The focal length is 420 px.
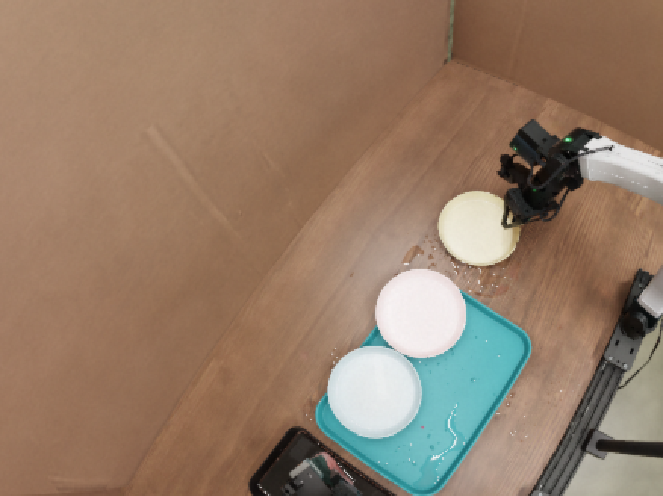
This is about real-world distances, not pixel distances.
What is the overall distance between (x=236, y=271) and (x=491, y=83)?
2.767ft

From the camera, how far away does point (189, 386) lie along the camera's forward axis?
906 millimetres

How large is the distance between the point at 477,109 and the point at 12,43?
1.04 metres

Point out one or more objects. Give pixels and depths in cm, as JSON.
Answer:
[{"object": "pale yellow plate", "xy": [471, 223], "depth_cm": 90.9}, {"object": "light blue plate", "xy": [392, 393], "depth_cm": 79.9}, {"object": "teal tray", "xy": [473, 384], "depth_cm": 77.9}, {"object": "pale pink plate", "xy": [415, 321], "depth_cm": 84.0}]

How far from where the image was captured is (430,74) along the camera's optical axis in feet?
3.56

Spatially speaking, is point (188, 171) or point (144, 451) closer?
point (188, 171)

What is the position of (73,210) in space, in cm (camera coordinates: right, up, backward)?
(-33.2, 4.2, -47.0)

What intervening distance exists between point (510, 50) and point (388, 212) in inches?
21.77

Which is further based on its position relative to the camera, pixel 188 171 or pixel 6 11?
pixel 188 171

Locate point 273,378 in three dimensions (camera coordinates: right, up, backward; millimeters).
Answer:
(-132, -278, -875)

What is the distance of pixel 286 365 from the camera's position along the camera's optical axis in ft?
2.89

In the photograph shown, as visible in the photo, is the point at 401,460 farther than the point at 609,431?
No

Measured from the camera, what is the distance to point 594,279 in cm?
80.1

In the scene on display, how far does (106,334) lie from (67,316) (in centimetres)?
9.7

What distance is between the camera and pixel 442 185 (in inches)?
38.11

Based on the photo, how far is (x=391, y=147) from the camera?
103.9 cm

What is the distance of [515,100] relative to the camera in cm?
102.7

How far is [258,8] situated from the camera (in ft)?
1.73
